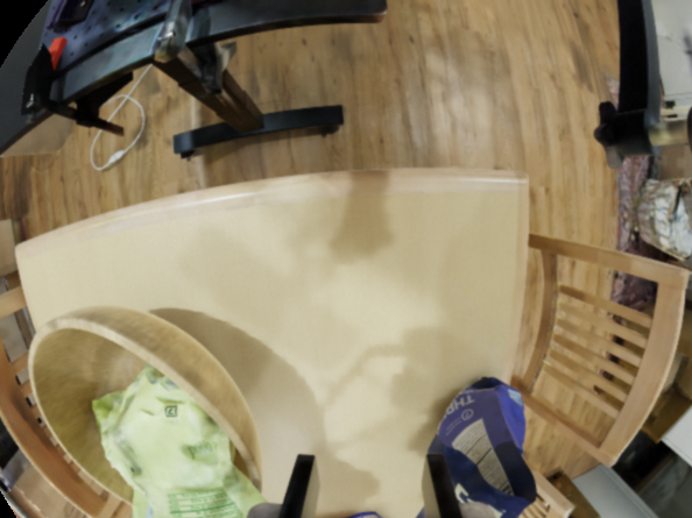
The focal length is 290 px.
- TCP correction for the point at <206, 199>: 16.4 cm to the left / 13.0 cm up
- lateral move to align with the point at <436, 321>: 7.5 cm to the right
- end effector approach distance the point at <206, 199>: 17.4 cm
